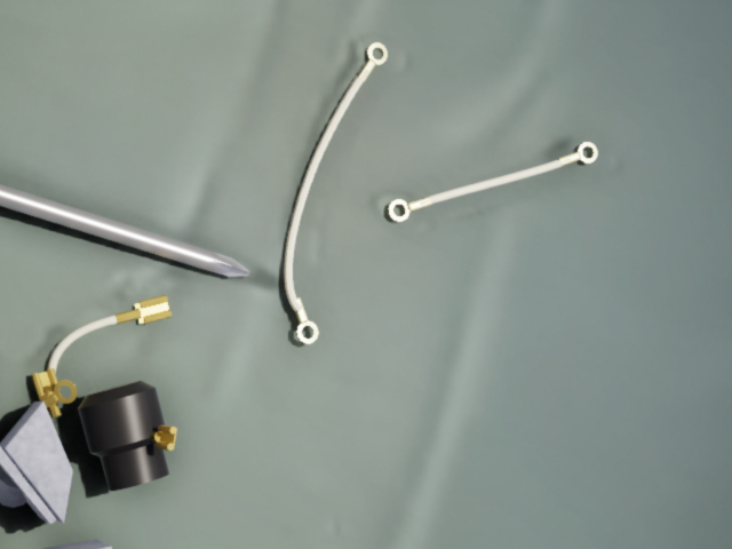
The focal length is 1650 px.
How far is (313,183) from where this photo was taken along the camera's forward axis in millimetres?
507

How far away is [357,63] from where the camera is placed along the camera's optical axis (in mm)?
514

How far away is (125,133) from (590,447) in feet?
0.58

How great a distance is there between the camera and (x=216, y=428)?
49.2 centimetres

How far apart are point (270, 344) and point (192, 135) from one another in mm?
67

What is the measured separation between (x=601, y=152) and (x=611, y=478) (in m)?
0.11

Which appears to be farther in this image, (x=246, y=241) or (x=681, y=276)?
(x=681, y=276)

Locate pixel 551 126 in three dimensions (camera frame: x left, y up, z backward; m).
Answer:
(-0.060, 0.048, -0.533)

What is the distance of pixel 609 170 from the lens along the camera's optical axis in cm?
53.8

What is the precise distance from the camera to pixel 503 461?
0.52 m

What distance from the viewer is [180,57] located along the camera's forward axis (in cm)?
49.7

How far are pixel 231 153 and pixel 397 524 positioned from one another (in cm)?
12.4

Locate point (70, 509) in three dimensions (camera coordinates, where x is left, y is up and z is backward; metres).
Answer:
(0.086, -0.068, -0.477)

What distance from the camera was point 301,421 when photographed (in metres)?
0.50

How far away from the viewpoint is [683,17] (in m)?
0.55

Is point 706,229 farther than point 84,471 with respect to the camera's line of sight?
Yes

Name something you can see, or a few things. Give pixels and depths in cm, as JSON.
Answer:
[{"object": "short white wire", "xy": [522, 173], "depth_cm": 52.4}, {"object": "grey switch", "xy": [31, 469], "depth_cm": 45.2}, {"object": "long white wire", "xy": [319, 153], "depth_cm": 50.5}]
